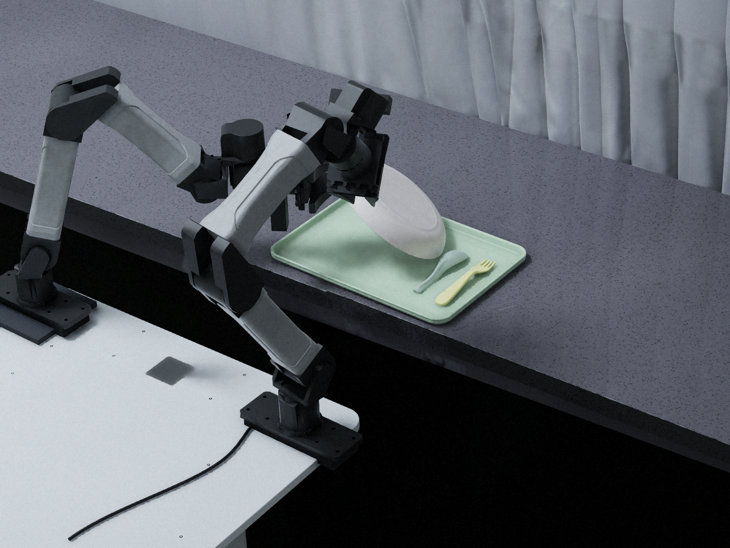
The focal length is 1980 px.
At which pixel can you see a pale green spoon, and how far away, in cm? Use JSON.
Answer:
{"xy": [443, 264], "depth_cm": 326.5}

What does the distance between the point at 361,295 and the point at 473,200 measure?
13.75 inches

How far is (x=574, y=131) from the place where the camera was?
3.621 m

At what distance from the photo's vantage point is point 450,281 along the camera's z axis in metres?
3.254

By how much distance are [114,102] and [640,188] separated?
3.149 feet

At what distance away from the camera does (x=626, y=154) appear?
3.586 m

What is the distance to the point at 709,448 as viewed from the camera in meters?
2.908

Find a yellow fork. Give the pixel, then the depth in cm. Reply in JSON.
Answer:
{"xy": [451, 293], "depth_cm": 320.5}

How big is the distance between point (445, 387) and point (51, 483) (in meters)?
0.667

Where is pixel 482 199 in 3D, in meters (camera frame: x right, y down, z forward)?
(0.206, -0.131, 3.468)

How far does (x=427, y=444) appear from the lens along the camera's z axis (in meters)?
3.339

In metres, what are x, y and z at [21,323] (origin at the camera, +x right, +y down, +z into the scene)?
(-0.582, 0.084, 3.346)

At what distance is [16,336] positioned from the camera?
3335 millimetres

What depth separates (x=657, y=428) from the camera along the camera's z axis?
2.952 m

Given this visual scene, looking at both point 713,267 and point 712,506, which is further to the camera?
point 713,267

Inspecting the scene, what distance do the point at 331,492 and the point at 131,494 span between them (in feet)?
2.153

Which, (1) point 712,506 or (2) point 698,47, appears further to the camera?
(2) point 698,47

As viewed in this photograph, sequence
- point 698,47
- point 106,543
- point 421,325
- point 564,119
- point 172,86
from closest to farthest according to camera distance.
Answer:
point 106,543, point 421,325, point 698,47, point 564,119, point 172,86

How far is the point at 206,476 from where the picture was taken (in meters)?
3.010
